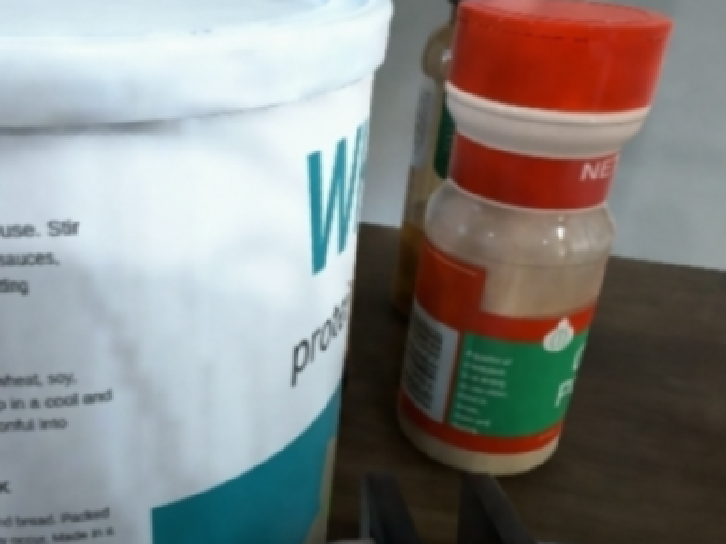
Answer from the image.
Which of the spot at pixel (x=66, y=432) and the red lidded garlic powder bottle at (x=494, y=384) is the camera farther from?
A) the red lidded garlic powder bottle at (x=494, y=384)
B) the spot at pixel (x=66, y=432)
A) the red lidded garlic powder bottle at (x=494, y=384)
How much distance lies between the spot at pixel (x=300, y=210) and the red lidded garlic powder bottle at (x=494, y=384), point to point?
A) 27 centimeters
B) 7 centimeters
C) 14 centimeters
C) 14 centimeters
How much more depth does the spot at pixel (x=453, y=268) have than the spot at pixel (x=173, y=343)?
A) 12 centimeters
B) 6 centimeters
A) 12 centimeters
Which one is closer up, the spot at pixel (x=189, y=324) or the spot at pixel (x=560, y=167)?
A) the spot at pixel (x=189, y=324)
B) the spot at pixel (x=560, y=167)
A) the spot at pixel (x=189, y=324)
